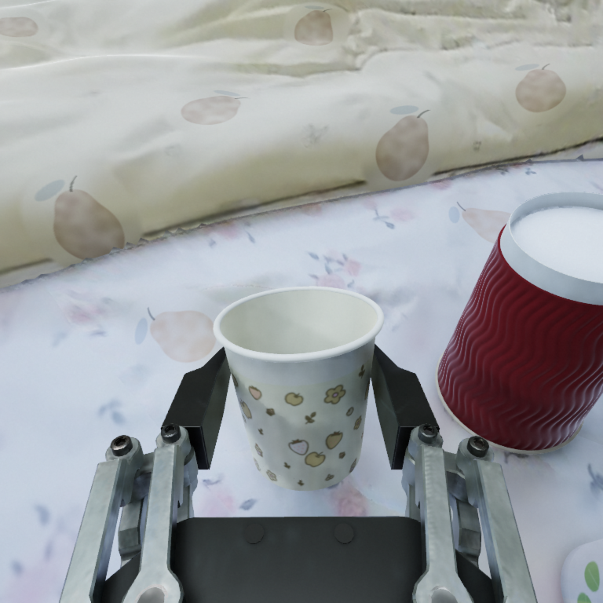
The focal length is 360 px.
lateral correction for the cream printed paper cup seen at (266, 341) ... Left by 0.7 in.
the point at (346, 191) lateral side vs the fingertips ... Right.
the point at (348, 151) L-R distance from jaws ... Right by 1.7 in.
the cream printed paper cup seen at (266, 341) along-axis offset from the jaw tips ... 0.3 in.
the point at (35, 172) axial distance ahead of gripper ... 6.0 in.
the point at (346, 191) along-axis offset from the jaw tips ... 8.4 in.
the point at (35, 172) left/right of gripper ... Left.
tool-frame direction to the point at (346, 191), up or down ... Up.
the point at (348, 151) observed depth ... 12.9 in.
